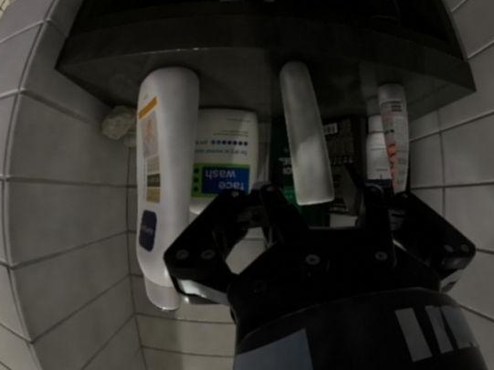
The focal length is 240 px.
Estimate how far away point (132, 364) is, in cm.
27.7
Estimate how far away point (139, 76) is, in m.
0.205
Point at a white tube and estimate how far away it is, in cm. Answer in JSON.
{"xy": [397, 113], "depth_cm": 21.1}
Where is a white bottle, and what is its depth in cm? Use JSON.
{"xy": [164, 200], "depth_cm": 18.2}
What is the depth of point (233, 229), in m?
0.134
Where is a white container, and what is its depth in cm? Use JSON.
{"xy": [298, 95], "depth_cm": 18.0}
